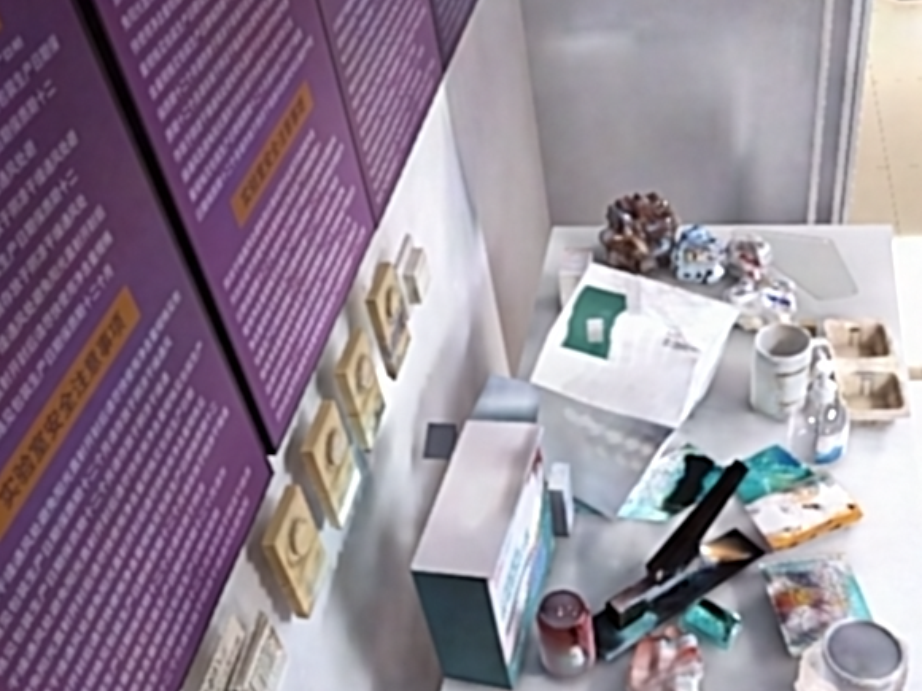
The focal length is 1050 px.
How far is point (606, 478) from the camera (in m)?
1.454
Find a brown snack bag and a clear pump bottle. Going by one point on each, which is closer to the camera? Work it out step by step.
Brown snack bag: pixel (643, 235), depth ≈ 183.0 cm
Clear pump bottle: pixel (814, 447), depth ≈ 146.4 cm
Depths: 146.4 < 183.0
Closer: clear pump bottle
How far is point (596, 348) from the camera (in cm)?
146.7
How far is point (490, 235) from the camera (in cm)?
219.2
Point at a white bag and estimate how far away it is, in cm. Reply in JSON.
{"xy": [623, 347], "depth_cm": 146.2}
